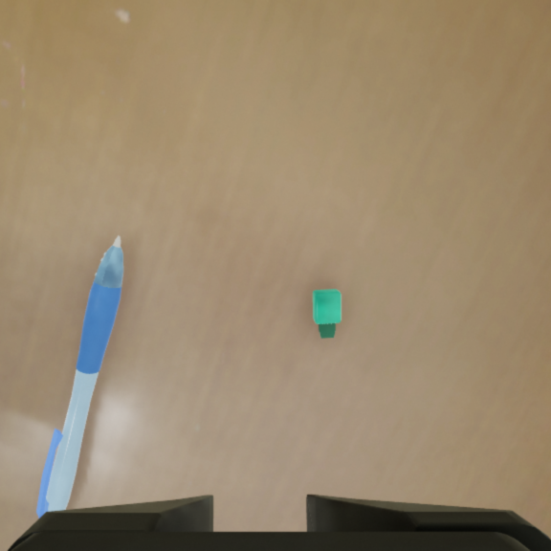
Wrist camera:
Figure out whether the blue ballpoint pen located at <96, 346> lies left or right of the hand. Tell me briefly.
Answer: Left, I think.
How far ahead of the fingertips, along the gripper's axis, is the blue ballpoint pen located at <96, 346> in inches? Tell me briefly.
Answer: Roughly 0.8 in.
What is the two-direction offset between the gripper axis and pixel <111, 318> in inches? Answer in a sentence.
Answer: The move is 2.2 in to the left and 2.5 in up.
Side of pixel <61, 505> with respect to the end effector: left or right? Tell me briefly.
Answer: Should be left.
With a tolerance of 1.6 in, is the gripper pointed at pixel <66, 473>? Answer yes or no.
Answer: No.
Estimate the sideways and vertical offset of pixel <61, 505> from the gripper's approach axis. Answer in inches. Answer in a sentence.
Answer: To center pixel <61, 505> on the tool axis, the gripper moves 3.3 in to the left and 0.7 in down.
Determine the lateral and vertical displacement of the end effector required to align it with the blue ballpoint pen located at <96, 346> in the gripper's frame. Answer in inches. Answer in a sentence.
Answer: The alignment correction needed for the blue ballpoint pen located at <96, 346> in the gripper's own frame is 2.5 in to the left and 2.1 in up.
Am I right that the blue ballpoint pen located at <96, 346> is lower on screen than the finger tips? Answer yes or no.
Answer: No.
